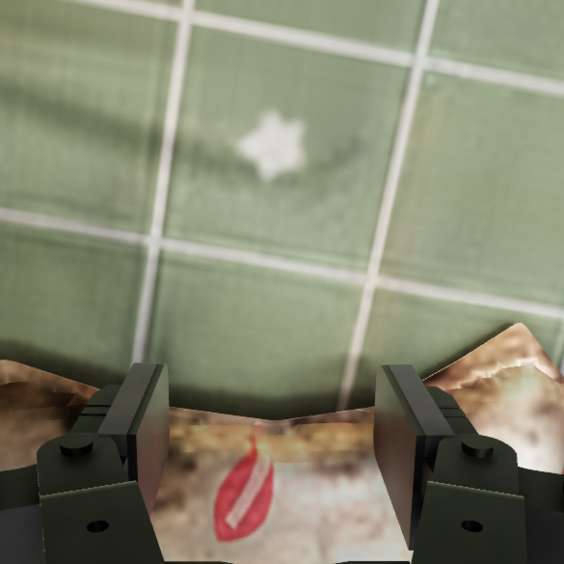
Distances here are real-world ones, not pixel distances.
What's the spatial distance between pixel (174,1) and pixel (428,34)? ~54 mm.
What's the camera depth reading for pixel (113,289)? ~166 mm.
Distance from camera to pixel (174,1): does it exceed 300 mm? (Y/N) N.
I want to know how far pixel (48,40) is from the camera. ~152 mm.
distance from camera to pixel (133,3)? ~151 mm.
How far does the camera sit from pixel (339,471)? ~161 mm.
Given 100 mm, is pixel (428,34) nearer the camera than that? (Y/N) N.
If you measured straight from pixel (78,145) to pixel (339,471) with a ruler, what would you get? ~92 mm.
